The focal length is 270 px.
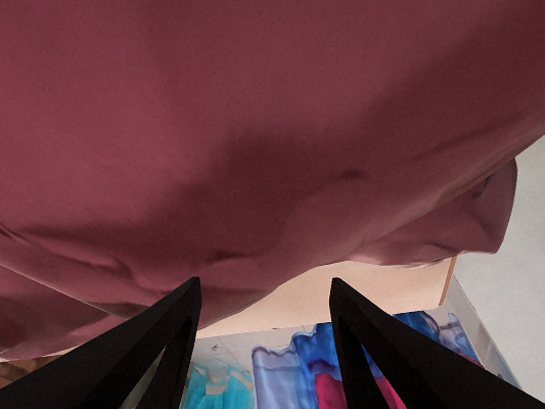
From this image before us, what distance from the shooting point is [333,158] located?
10.4 cm

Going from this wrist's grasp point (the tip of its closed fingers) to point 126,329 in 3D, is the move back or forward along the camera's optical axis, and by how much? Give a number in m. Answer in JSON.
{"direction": "back", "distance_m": 0.046}

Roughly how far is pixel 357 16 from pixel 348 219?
7.7 centimetres

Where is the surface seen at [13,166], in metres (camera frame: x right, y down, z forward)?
(-0.095, -0.014, 0.104)

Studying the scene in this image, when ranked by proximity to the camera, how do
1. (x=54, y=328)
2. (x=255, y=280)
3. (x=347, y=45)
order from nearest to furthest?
1. (x=347, y=45)
2. (x=255, y=280)
3. (x=54, y=328)

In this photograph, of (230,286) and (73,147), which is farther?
(230,286)

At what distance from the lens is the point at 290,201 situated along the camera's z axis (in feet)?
0.38

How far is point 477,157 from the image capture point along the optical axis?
0.11 metres

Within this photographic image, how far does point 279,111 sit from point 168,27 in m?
0.04

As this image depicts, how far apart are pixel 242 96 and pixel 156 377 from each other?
95 mm

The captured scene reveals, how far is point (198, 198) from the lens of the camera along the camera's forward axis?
11.7 centimetres

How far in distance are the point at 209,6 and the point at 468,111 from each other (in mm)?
90

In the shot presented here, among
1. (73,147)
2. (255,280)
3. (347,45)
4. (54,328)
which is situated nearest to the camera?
(347,45)

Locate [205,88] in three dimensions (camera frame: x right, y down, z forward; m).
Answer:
(-0.022, -0.037, 0.089)

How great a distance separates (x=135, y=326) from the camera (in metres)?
0.07

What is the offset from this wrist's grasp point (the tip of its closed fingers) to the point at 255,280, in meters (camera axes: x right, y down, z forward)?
(-0.007, 0.007, 0.037)

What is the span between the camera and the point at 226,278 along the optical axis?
149 millimetres

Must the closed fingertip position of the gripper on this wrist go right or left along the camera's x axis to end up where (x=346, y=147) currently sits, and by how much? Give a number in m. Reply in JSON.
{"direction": "right", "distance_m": 0.030}

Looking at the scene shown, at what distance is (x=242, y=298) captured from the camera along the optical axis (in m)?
0.17

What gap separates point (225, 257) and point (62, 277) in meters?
0.09

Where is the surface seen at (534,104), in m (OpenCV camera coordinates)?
(0.089, -0.034, 0.090)

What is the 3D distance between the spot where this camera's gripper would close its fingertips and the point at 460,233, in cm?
14.9

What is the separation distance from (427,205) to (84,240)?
176mm

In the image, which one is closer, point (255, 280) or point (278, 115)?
point (278, 115)

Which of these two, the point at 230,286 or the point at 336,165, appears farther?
the point at 230,286

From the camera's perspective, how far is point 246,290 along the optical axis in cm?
16.4

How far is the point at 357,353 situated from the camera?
3.69 inches
